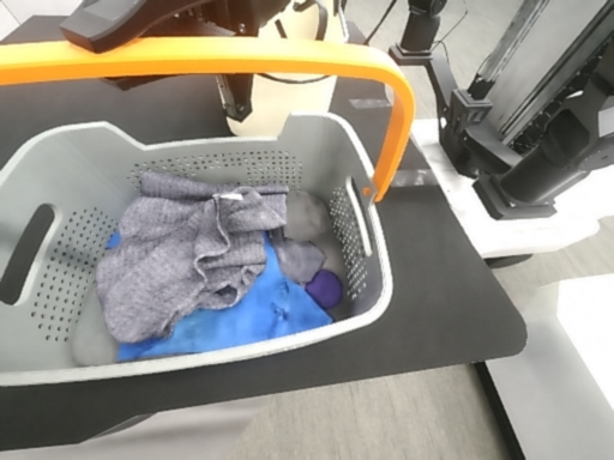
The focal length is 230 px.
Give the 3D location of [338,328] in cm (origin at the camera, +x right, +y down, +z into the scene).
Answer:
(2.6, 8.0, 18.6)

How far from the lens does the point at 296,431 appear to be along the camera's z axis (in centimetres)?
85.7

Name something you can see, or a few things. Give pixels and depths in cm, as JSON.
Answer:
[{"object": "heathered grey cloth", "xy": [155, 265], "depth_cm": 25.0}, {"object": "grey plastic laundry basket", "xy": [96, 176], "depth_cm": 30.5}, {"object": "purple cloth", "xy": [332, 292], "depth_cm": 32.6}]

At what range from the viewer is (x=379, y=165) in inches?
8.72

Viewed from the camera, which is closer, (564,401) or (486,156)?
(486,156)

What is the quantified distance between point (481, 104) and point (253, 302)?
715 mm

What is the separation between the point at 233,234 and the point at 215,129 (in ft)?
1.226

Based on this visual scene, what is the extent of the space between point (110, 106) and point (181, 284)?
616 millimetres

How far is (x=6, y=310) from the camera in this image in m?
0.208

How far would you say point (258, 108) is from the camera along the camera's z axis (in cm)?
46.4

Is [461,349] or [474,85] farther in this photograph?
[474,85]

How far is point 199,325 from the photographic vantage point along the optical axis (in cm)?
25.4

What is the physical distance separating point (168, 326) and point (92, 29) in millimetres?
245

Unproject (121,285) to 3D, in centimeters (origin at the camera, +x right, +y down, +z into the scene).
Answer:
(-18.7, 5.6, 23.2)

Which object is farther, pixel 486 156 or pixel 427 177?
pixel 486 156

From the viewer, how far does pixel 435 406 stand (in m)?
0.919

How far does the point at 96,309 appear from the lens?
0.900 feet

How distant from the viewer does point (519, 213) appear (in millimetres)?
430
